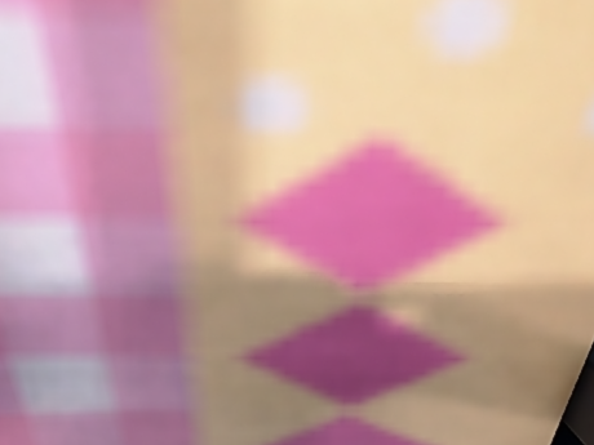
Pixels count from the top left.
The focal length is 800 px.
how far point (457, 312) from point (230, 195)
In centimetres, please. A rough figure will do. about 3 cm
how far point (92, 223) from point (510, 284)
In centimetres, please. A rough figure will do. about 4 cm
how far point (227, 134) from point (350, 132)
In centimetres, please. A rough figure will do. about 1 cm
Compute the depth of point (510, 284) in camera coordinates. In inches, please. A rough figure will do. about 3 in
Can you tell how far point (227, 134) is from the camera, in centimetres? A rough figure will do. about 7 cm
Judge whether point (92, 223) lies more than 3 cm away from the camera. yes
